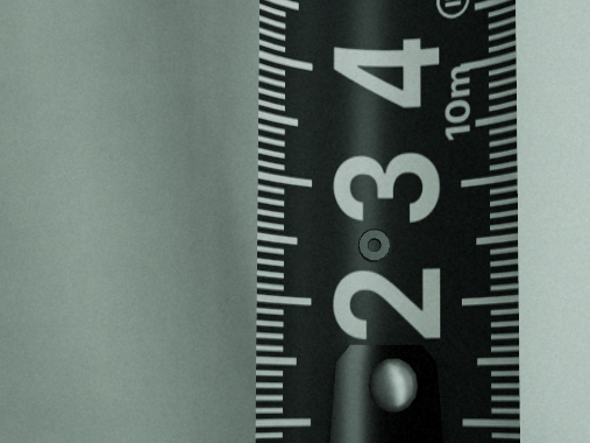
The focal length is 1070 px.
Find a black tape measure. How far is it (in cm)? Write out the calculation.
Pixel: (424, 421)
Edge pixels: (257, 280), (519, 280)
Size in pixels = 519 − 257 = 262 px
True size ≈ 2.1 cm
Distance = focal length × true size ÷ size in pixels = 1070 × 2.1 ÷ 262 = 8.6 cm
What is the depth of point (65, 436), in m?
0.160
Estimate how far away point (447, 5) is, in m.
0.092
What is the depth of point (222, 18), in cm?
16.4
